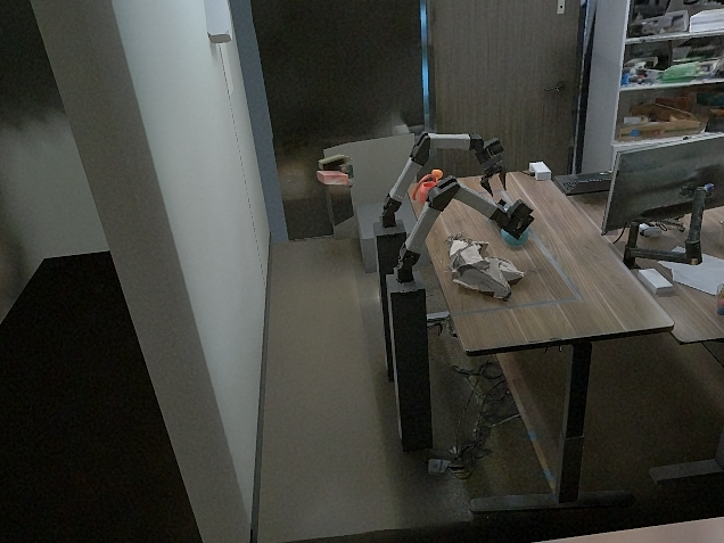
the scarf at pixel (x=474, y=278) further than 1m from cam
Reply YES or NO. YES.
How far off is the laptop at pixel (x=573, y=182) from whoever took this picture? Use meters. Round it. 3.5
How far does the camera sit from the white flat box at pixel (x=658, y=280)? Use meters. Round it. 2.6
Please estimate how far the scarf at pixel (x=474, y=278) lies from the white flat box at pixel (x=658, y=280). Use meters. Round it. 0.7
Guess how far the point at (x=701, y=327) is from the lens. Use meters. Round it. 2.4
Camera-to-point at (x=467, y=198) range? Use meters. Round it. 2.5
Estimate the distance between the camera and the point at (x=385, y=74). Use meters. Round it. 4.4
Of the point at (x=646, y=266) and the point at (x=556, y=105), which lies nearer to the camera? point at (x=646, y=266)
